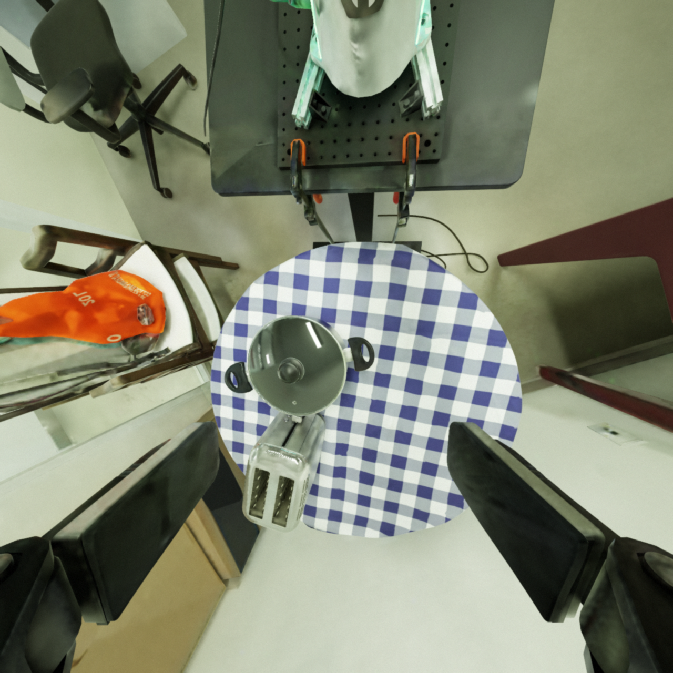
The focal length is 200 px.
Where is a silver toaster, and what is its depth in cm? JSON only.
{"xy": [281, 472], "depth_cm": 43.5}
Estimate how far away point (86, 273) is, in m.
0.841
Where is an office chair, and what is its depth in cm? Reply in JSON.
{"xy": [102, 83], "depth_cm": 87.3}
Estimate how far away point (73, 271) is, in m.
0.803
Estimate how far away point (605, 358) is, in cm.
108.1
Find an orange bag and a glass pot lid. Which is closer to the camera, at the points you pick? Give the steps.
Orange bag: pixel (69, 312), depth ~ 72.8 cm
Glass pot lid: pixel (280, 370), depth ~ 43.2 cm
Compare the depths: 43.2 < 72.8
Closer: glass pot lid
